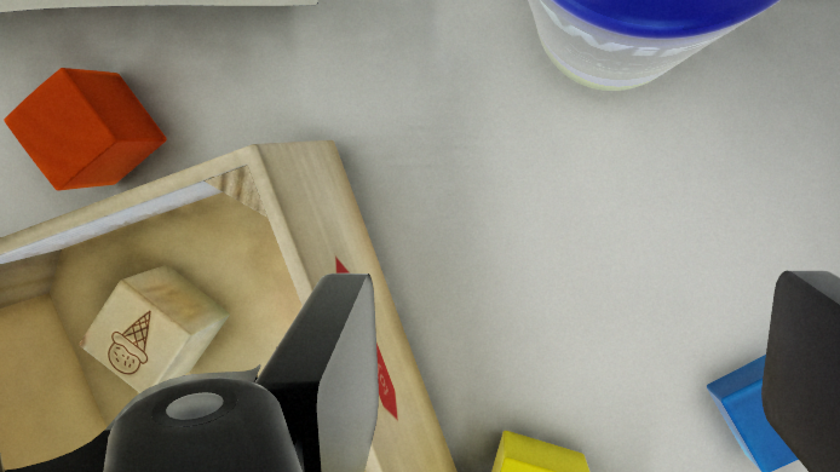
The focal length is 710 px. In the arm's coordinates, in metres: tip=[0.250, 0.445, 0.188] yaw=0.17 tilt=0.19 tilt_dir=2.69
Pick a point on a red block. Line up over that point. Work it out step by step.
Red block: pixel (58, 133)
Going straight down, the gripper lands at: (570, 214)
Gap right in the image ≈ -0.165 m
Gap up in the image ≈ 0.027 m
Image right, in the arm's axes = (cos(yaw), sin(yaw)) = (cos(0.17), sin(0.17)) = (0.986, 0.169)
Image up, in the arm's axes = (-sin(yaw), cos(yaw)) = (-0.169, 0.986)
Move = gap right * image right + gap up * image up = -0.165 * (0.986, 0.169) + 0.027 * (-0.169, 0.986) = (-0.167, -0.001) m
Target = tip + move = (0.250, 0.445) + (-0.167, -0.001) = (0.083, 0.444) m
Distance to move = sqrt((-0.167)^2 + (-0.001)^2) = 0.167 m
Lined up before moving (within 0.02 m)? 0.167 >= 0.02, so no
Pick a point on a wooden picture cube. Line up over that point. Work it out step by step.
Wooden picture cube: pixel (132, 321)
Going straight down, the gripper lands at: (570, 214)
Gap right in the image ≈ -0.143 m
Gap up in the image ≈ -0.034 m
Image right, in the arm's axes = (cos(yaw), sin(yaw)) = (cos(0.17), sin(0.17)) = (0.986, 0.169)
Image up, in the arm's axes = (-sin(yaw), cos(yaw)) = (-0.169, 0.986)
Move = gap right * image right + gap up * image up = -0.143 * (0.986, 0.169) + (-0.034) * (-0.169, 0.986) = (-0.135, -0.058) m
Target = tip + move = (0.250, 0.445) + (-0.135, -0.058) = (0.115, 0.387) m
Distance to move = sqrt((-0.135)^2 + (-0.058)^2) = 0.147 m
Lined up before moving (within 0.02 m)? 0.147 >= 0.02, so no
